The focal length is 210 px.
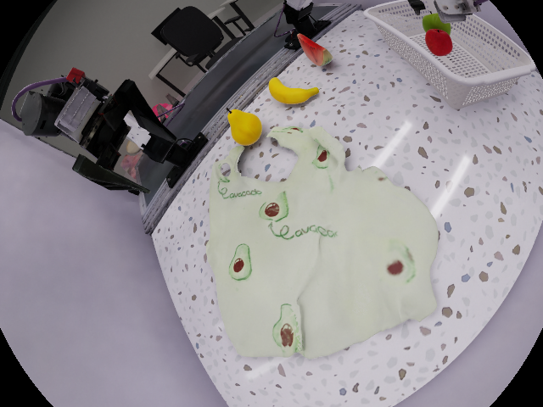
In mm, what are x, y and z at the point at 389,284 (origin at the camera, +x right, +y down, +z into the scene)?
(163, 112, 238)

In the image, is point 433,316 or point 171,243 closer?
point 433,316

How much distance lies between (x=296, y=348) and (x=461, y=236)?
29.3 centimetres

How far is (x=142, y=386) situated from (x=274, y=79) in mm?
764

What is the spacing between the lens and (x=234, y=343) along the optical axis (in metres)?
0.317

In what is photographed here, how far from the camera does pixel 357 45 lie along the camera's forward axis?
0.410 meters

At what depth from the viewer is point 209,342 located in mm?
359

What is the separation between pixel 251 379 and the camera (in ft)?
0.942

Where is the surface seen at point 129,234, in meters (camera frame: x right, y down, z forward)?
(-0.466, 0.102, 0.559)

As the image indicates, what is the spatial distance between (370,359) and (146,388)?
0.415 meters

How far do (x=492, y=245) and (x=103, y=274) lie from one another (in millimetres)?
778

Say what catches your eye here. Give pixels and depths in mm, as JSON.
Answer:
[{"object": "red watermelon slice", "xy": [312, 51], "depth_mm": 412}, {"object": "light green avocado-print sheet", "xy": [299, 242], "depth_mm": 316}, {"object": "yellow pear", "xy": [238, 119], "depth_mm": 410}, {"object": "yellow banana", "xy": [293, 93], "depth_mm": 408}, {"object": "white plastic basket", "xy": [451, 97], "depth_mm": 221}, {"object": "red apple", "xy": [437, 44], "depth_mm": 242}]

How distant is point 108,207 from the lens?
1.821ft

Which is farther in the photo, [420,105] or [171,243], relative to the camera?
[171,243]

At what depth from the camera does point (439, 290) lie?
0.200 metres

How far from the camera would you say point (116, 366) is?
8.90 inches

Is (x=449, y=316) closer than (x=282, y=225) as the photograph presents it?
Yes

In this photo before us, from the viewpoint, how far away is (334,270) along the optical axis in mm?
284
